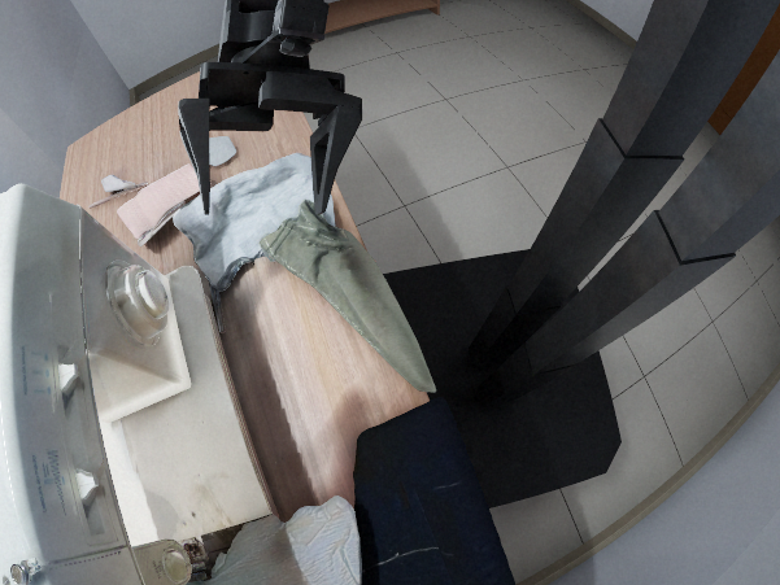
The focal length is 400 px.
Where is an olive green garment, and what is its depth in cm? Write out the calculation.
Position in the image: (326, 263)
Opposite edges: (345, 319), (384, 276)
Size in the image = sqrt((384 - 345)^2 + (319 - 276)^2) = 58 px
True size: about 6.1 cm
Depth = focal length * true size / size in the image = 400 * 6.1 / 58 = 42.1 cm
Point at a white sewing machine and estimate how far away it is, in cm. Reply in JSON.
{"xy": [46, 304], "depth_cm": 20.2}
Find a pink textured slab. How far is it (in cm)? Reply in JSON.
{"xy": [136, 213], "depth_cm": 47.0}
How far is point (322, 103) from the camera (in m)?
0.235
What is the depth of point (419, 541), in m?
0.334
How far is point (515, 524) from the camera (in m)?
0.976
